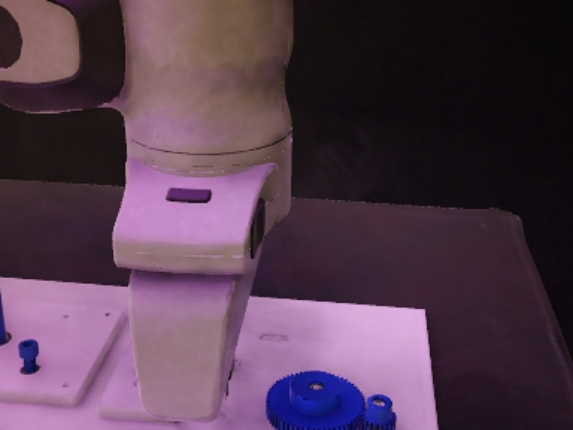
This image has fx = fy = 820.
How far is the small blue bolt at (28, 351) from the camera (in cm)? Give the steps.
Actual size ≈ 2.2 cm
Opposite edges: (28, 339), (28, 372)
Size in the image = 372 - 339 = 33 px
Depth = focal length × actual size / size in the image = 820 × 2.2 / 33 = 54.7 cm
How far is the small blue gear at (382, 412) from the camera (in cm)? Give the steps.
Actual size ≈ 2.0 cm
Opposite edges: (362, 412), (395, 412)
Size in the image = 395 - 362 = 33 px
Depth = focal length × actual size / size in the image = 820 × 2.0 / 33 = 49.7 cm
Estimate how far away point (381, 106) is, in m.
1.21
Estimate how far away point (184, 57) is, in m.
0.38
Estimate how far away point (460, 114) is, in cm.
113.0
